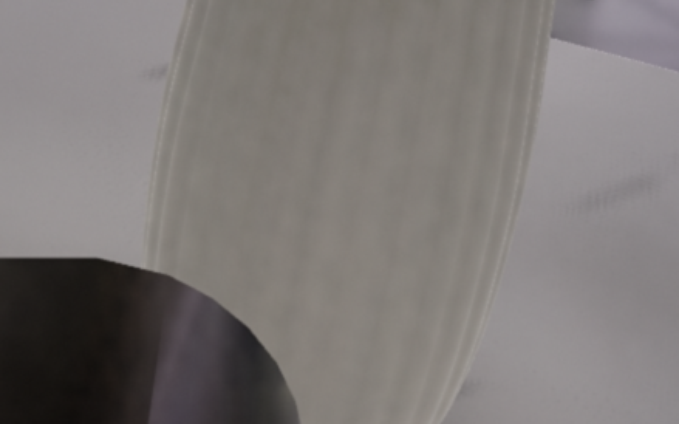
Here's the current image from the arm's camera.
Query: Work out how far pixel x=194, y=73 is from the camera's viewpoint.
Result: 246 mm from the camera.
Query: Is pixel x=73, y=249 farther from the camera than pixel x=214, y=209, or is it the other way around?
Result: It's pixel x=73, y=249.
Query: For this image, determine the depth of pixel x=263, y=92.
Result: It's 231 mm away.
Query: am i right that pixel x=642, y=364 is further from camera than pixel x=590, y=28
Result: No.
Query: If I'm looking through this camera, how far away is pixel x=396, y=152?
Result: I'd say 234 mm.
